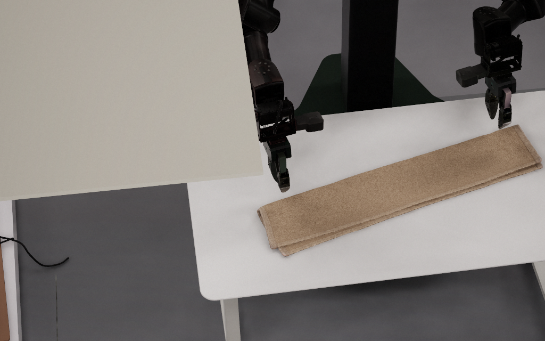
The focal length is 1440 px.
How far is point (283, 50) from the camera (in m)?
5.388
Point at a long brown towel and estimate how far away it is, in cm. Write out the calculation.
Position in the image: (282, 223)
Opposite edges: (266, 233), (530, 142)
Size in pixels = √((530 − 266)² + (233 − 142)²) = 279 px
True size ≈ 79.1 cm
Distance = focal length × true size ÷ size in pixels = 1440 × 79.1 ÷ 279 = 408.3 cm
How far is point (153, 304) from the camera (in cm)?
463.8
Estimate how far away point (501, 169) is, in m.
3.933
